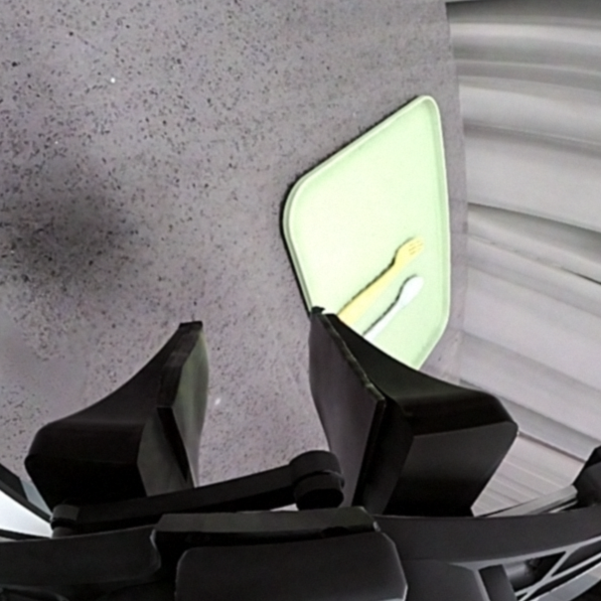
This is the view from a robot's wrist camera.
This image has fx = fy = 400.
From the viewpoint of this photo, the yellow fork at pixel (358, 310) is 0.392 m away.
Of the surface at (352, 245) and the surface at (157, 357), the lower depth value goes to the surface at (157, 357).
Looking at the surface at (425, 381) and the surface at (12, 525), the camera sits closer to the surface at (425, 381).
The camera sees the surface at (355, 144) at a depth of 0.308 m.
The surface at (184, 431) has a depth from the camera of 0.079 m.
